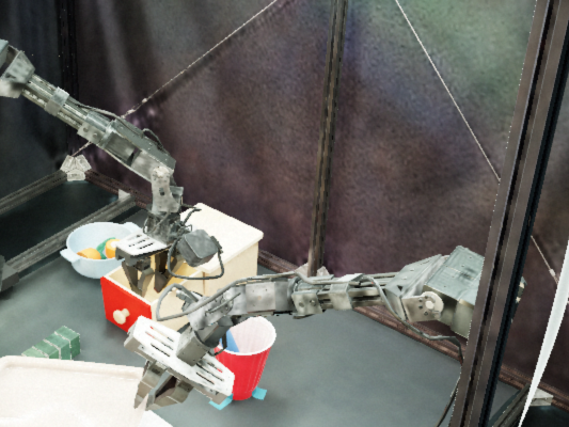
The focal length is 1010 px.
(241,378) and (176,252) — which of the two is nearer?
(241,378)

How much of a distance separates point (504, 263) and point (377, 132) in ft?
3.298

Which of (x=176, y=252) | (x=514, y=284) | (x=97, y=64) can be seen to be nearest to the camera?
(x=514, y=284)

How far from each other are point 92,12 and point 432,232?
76.8 cm

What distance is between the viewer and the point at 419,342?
169.9 cm

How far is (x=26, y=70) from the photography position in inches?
59.12

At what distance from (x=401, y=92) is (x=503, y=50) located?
0.188 metres

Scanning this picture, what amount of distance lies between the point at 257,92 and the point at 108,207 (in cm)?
42.5

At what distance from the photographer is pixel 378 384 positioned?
160.2cm

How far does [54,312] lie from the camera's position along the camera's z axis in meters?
1.708

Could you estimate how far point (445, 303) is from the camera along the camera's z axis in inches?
39.86

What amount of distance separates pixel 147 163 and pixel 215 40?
303 mm

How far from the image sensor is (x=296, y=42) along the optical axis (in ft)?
5.336

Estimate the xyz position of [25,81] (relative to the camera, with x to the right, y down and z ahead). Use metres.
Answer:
(-0.378, -0.192, 1.481)

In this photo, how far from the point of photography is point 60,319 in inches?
66.62

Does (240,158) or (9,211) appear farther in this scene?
(9,211)

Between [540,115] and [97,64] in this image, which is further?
[97,64]

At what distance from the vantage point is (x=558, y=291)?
27.33 inches

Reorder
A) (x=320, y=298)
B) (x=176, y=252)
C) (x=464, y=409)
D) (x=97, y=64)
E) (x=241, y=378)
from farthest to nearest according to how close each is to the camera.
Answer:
(x=97, y=64), (x=176, y=252), (x=241, y=378), (x=320, y=298), (x=464, y=409)

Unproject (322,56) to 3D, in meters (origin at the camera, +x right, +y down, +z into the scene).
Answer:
(0.061, -0.250, 1.606)

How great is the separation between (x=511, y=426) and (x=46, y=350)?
72.2 cm

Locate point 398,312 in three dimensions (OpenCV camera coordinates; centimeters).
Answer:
(11.9, 10.3, 104.9)

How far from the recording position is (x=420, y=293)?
1058 millimetres
